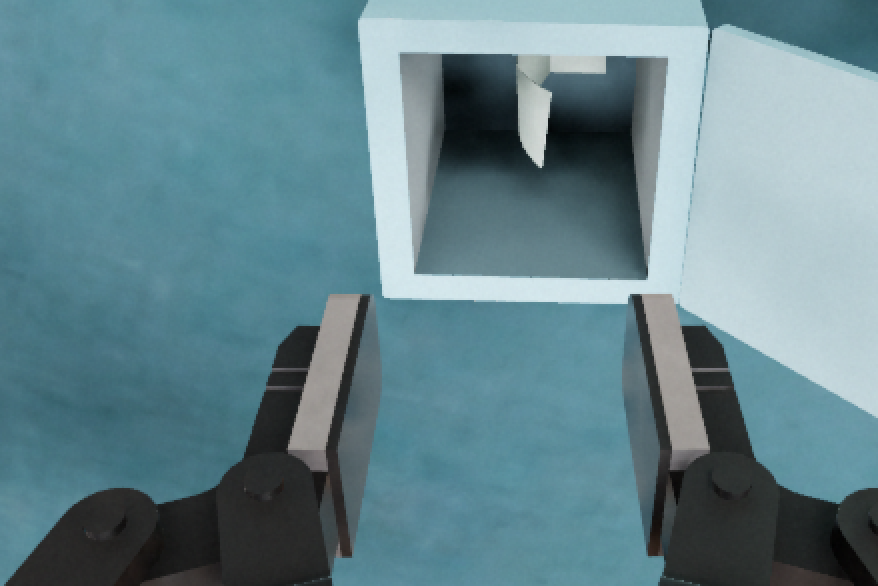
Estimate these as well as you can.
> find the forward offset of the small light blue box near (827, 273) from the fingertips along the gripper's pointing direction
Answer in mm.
37 millimetres
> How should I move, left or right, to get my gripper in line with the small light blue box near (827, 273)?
Right
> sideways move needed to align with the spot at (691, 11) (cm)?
Right by 3.8 centimetres
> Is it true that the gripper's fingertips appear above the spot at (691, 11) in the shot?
No
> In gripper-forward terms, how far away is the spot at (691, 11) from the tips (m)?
0.071 metres
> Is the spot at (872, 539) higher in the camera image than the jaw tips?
No
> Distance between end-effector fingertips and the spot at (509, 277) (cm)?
8.3 centimetres
